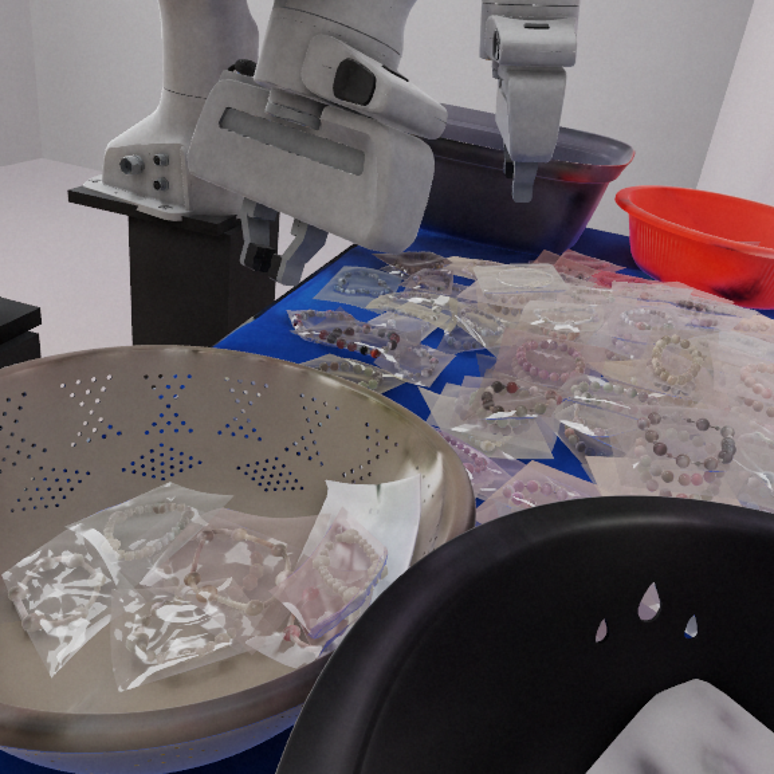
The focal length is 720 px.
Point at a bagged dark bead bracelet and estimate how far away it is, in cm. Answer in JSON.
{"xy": [670, 443], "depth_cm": 46.5}
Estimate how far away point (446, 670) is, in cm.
26.0
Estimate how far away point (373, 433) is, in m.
0.416
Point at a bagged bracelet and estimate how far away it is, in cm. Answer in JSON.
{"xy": [141, 541], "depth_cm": 36.1}
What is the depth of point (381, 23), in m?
0.448
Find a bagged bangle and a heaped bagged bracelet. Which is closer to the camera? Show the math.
Bagged bangle: pixel (513, 285), depth ≈ 72.6 cm
Heaped bagged bracelet: pixel (431, 356), depth ≈ 63.5 cm
Depths: 63.5 < 72.6
Closer to the camera: heaped bagged bracelet
